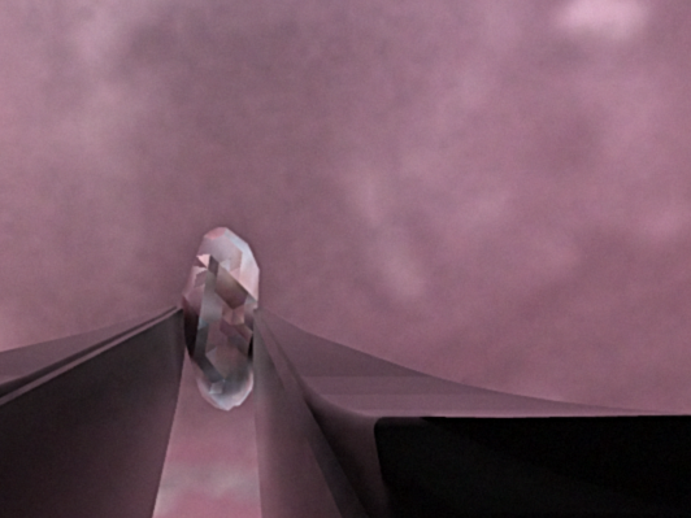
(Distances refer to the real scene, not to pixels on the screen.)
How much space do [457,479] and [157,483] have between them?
0.07 meters

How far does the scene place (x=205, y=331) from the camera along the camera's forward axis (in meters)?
0.09

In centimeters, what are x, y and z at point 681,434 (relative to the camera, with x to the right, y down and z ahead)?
(1.4, 0.7, 2.6)

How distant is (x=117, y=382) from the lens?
0.05m

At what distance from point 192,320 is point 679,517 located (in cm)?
7.8

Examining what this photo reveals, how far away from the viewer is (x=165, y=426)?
0.08m

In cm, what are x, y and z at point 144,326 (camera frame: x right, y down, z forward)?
(-3.2, 1.0, 6.1)

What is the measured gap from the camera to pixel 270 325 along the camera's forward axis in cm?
6.4

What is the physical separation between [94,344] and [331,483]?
3.6cm

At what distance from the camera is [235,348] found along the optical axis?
9.3 cm

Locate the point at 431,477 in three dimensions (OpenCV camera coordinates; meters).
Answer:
(0.004, 0.012, 0.029)

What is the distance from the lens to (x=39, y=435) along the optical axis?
0.03 meters

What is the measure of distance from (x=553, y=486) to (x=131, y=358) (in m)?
0.05

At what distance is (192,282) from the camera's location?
8.8 centimetres

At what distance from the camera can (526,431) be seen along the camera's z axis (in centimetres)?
3.4

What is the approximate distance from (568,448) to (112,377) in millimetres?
42

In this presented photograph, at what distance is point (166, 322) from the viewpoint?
72mm
